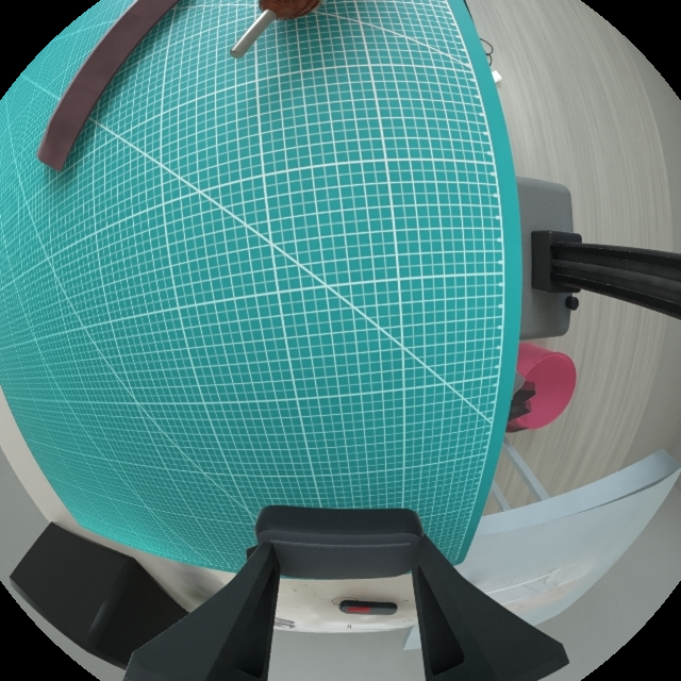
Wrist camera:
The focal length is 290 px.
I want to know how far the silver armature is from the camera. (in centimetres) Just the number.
6.5
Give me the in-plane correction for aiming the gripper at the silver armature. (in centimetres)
3.8 to the left, 20.8 up
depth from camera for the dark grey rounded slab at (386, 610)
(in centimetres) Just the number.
20.3
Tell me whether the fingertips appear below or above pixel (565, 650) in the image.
above
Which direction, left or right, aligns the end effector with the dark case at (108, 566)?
left
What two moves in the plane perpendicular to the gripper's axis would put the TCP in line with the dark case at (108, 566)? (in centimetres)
27.5 to the left, 20.1 down
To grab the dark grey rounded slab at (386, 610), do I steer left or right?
right
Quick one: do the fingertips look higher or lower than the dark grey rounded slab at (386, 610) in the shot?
higher
